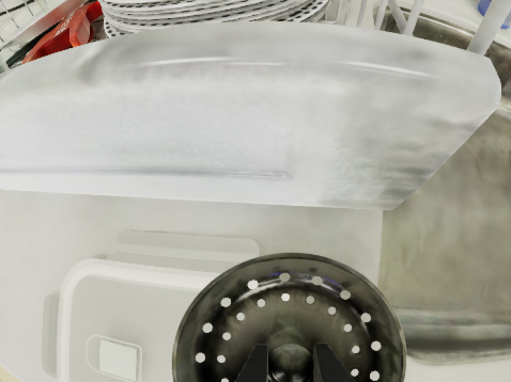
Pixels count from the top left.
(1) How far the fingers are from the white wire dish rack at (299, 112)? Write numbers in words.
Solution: Seventy-nine millimetres
